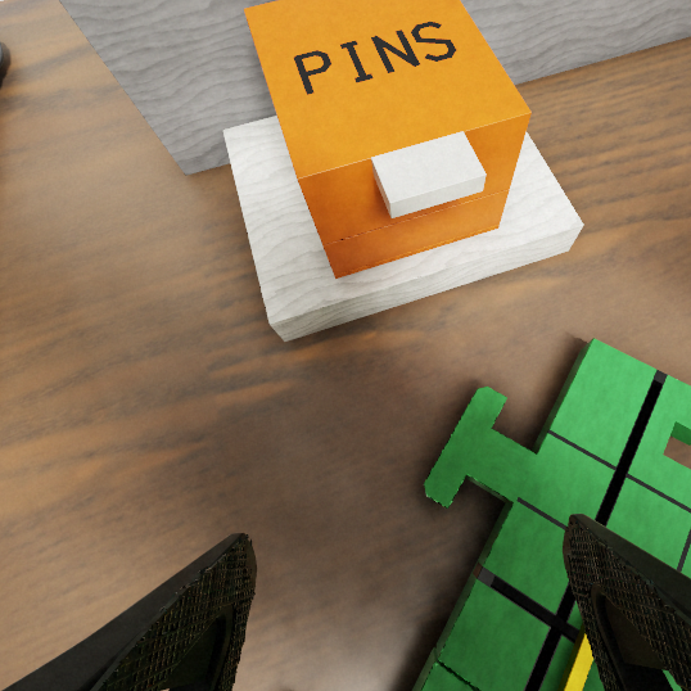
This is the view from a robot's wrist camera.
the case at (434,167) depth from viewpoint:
5 inches
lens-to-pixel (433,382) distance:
7 inches
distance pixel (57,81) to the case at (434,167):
11 inches
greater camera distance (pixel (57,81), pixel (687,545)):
pixel (57,81)
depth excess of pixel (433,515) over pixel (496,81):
1 inch
